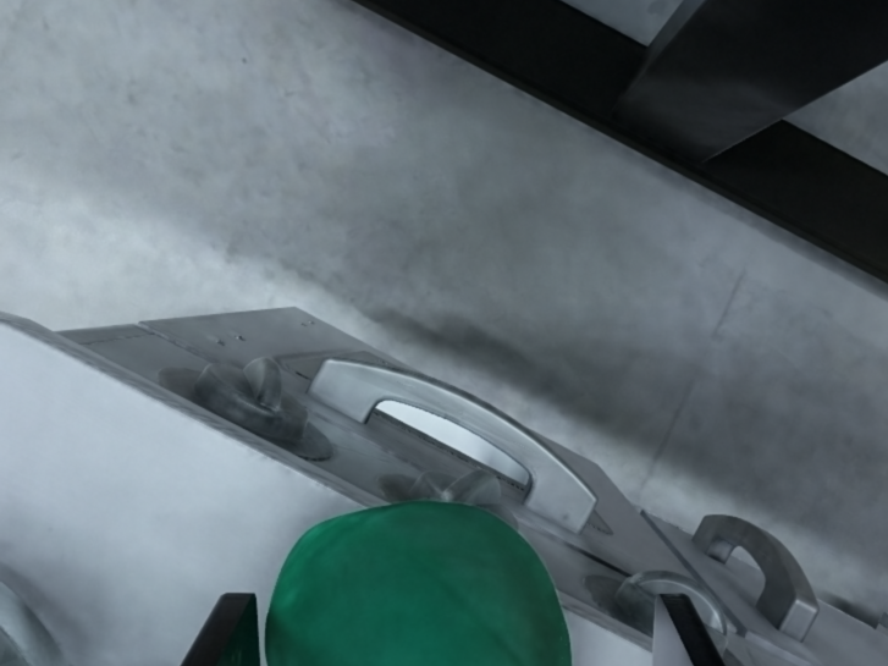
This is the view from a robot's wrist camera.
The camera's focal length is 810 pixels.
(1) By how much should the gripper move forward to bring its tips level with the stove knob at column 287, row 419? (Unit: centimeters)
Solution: Roughly 6.2 centimeters.
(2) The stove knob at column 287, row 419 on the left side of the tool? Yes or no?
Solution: yes
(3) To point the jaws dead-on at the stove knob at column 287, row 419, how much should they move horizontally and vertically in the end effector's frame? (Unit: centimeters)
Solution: Aligning the claw with the stove knob at column 287, row 419 in the tool frame takes 5.1 centimeters to the left and 2.4 centimeters up.
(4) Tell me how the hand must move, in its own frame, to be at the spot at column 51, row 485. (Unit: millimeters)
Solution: Using the gripper's own axes, the move from the fingertips to the spot at column 51, row 485 is 102 millimeters to the left, 19 millimeters up and 22 millimeters forward.
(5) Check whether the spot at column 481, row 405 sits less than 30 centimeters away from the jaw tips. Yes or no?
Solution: yes
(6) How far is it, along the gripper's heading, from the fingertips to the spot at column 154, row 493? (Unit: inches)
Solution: Something like 0.9 inches.
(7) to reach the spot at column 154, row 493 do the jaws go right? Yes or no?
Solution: no
